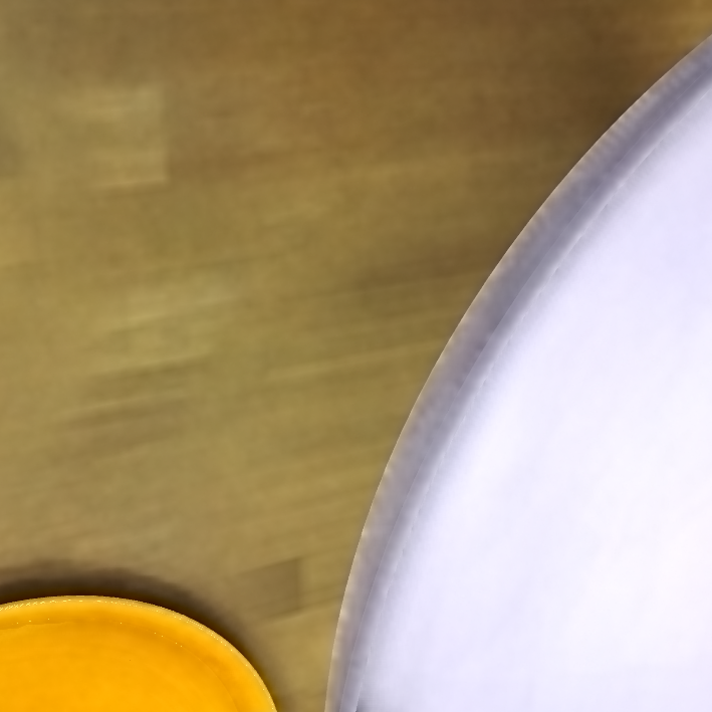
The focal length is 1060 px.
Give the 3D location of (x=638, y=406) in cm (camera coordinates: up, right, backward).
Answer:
(-0.7, 4.0, -15.1)

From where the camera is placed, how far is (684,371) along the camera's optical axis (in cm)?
15.3

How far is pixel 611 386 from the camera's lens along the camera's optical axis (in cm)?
14.8

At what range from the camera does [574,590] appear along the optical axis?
15.8cm

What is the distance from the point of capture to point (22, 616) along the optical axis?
12.52 inches

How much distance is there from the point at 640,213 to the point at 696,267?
0.014 meters

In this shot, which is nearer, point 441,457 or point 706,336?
point 441,457

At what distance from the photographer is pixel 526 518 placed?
0.150 meters

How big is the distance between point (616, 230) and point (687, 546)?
0.056 meters

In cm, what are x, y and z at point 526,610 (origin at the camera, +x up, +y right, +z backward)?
(-3.7, 2.5, -15.5)

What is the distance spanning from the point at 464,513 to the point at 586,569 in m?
0.026

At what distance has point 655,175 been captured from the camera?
13.9 cm

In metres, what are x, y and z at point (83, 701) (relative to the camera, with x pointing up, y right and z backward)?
(-0.111, -0.088, -0.341)

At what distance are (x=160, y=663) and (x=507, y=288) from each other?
0.264m

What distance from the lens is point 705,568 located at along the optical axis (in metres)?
0.169

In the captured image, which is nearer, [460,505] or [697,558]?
[460,505]

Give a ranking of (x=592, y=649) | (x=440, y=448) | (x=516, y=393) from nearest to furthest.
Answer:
(x=440, y=448) → (x=516, y=393) → (x=592, y=649)

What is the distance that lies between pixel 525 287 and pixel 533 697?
75mm

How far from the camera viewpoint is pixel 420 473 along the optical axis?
0.396 ft

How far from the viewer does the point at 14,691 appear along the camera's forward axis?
329 millimetres

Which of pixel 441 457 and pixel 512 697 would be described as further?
pixel 512 697

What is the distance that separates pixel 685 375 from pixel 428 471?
0.170ft

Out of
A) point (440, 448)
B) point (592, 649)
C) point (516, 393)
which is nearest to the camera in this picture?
point (440, 448)
